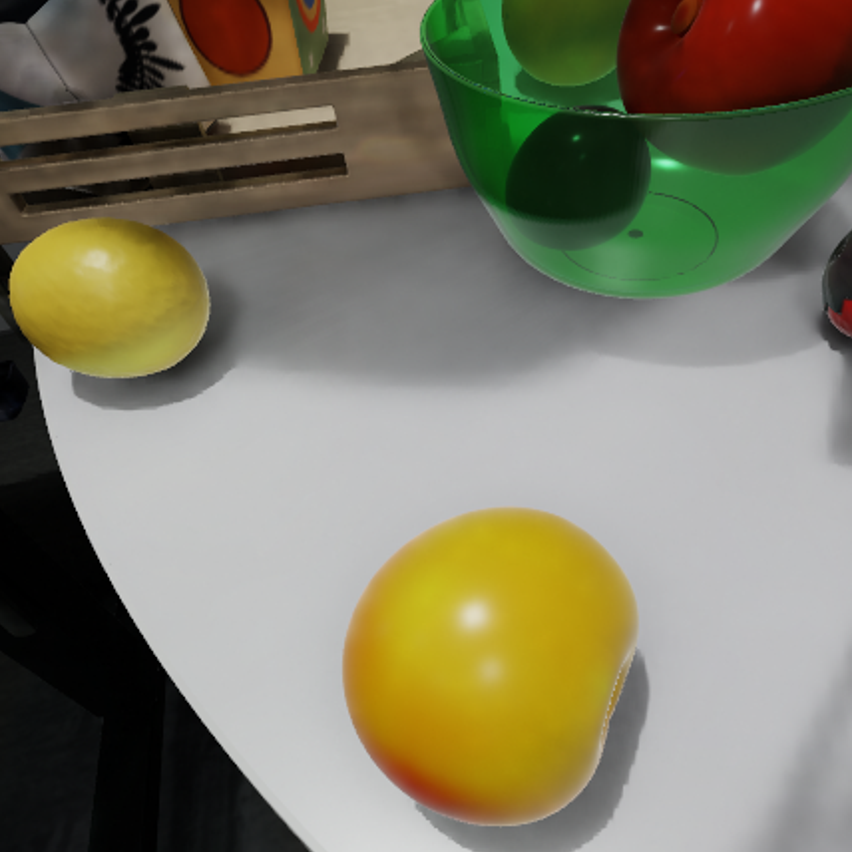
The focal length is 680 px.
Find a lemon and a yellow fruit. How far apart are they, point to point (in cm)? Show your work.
Lemon: at (144, 301), depth: about 20.9 cm
Yellow fruit: at (468, 634), depth: about 11.2 cm
Gap across the image: about 12.5 cm
Depth gap = 20.9 - 11.2 = 9.7 cm
Total distance = sqrt(gap across the image^2 + depth gap^2) = sqrt(12.5^2 + 9.7^2) = 15.8 cm
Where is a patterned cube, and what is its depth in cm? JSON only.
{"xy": [72, 4], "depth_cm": 26.3}
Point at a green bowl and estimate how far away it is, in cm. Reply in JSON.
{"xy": [659, 229], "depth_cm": 19.3}
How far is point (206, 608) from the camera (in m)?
0.182
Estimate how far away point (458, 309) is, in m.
0.254
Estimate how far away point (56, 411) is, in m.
0.236
